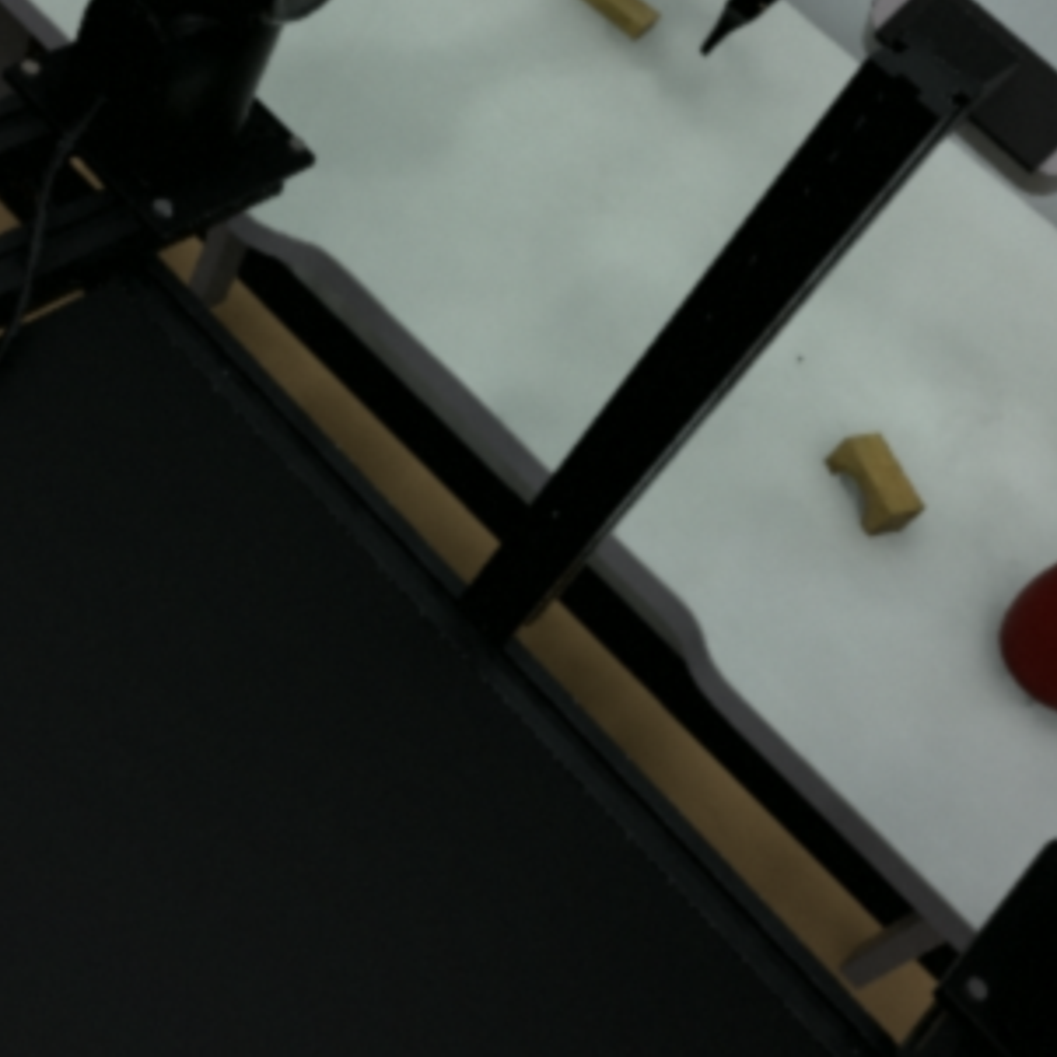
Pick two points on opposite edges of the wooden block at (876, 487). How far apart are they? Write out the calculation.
Real span ≈ 6.9 cm
Edges: (846, 437), (902, 531)
Span in pixels = √((902 − 846)² + (531 − 437)²) = 109 px
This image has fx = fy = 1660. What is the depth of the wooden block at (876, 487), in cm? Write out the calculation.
Depth = focal length × real span / span in pixels = 1660 × 6.9 / 109 = 105.1 cm
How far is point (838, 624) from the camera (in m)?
1.007
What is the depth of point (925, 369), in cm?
117.1
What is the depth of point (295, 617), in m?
0.732
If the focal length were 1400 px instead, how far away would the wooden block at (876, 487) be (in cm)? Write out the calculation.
Depth = focal length × real span / span in pixels = 1400 × 6.9 / 109 = 88.6 cm
